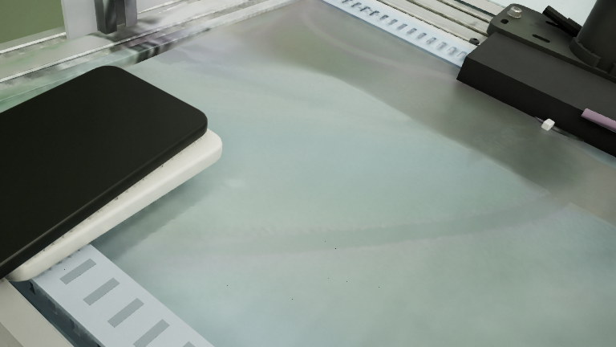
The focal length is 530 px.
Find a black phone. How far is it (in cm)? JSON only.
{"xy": [108, 140], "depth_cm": 24.5}
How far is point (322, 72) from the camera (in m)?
0.41
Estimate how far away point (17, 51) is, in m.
0.37
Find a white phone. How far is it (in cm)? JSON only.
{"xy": [110, 218], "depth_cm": 22.5}
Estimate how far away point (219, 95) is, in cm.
36.5
